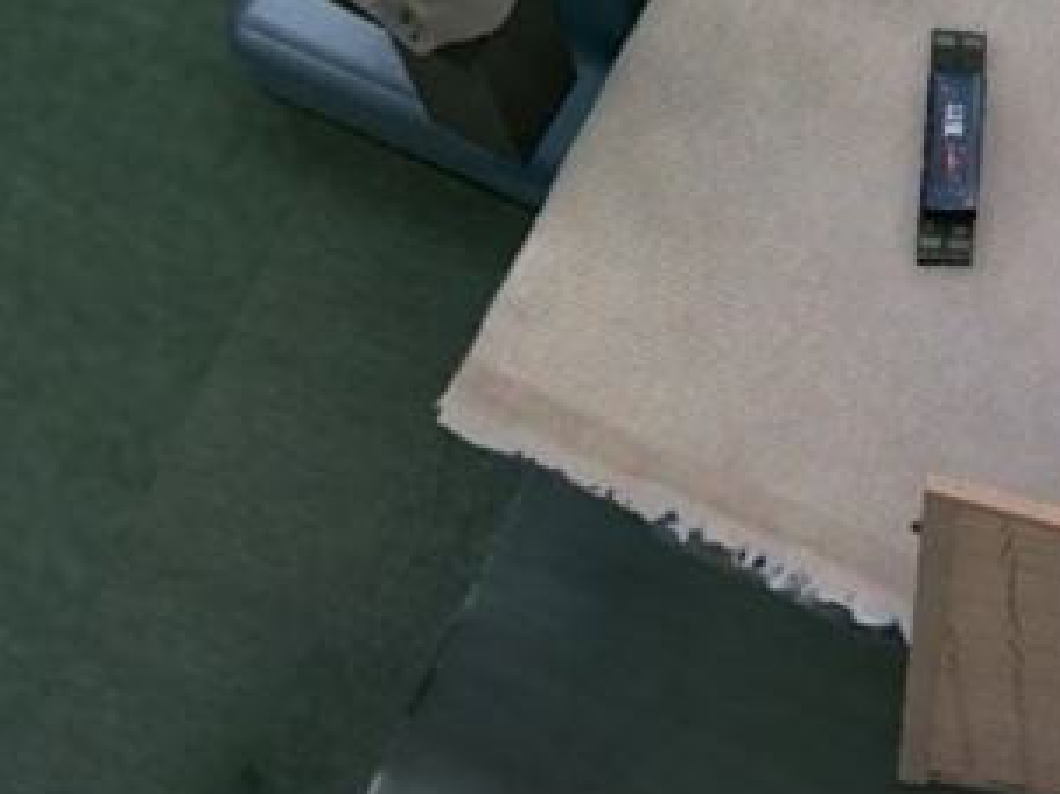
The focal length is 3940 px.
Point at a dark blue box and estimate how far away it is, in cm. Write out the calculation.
Position in the image: (949, 96)
Edge pixels: (949, 216), (959, 74)
Apparent size = √((959 - 949)² + (216 - 74)²) = 142 px
True size ≈ 16.6 cm
Depth = focal length × true size / apparent size = 3940 × 16.6 / 142 = 460.6 cm
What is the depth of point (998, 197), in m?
4.425
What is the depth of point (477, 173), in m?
5.115
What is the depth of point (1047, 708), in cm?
427.7
